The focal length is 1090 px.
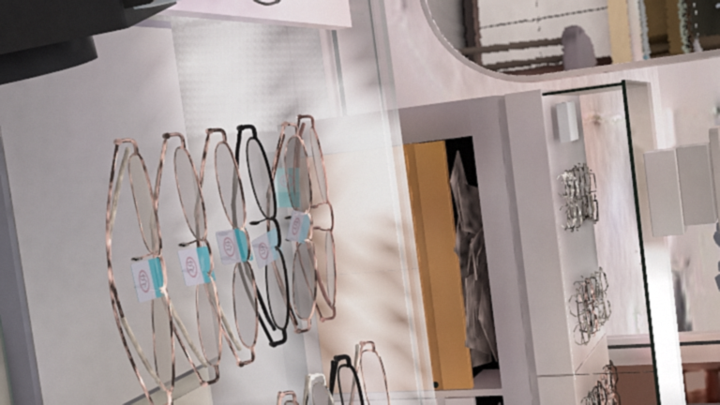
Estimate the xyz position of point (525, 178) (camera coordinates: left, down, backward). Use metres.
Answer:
(-0.360, -0.052, -2.372)

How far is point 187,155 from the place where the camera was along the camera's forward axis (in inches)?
21.91

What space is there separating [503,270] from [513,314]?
0.100 metres

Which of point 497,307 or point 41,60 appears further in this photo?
point 497,307

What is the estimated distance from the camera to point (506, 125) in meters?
2.397

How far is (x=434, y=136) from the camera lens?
2442 millimetres

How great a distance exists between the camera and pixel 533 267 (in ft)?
7.817

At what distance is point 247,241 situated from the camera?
0.606 metres

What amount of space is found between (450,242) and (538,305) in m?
0.239

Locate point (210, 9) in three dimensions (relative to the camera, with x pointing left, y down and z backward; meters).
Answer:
(0.084, -0.108, -0.612)

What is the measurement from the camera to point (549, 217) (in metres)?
2.360

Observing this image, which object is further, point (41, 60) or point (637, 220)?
point (637, 220)

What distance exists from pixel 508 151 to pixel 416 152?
0.207 m

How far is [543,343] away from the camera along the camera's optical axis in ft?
7.841

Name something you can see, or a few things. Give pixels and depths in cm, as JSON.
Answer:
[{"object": "rose gold eyeglasses", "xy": [314, 147], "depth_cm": 74.2}, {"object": "spectacles", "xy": [297, 185], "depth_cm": 70.1}]

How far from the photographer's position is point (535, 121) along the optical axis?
92.62 inches

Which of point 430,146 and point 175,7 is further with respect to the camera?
point 430,146

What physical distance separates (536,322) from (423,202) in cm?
36.6
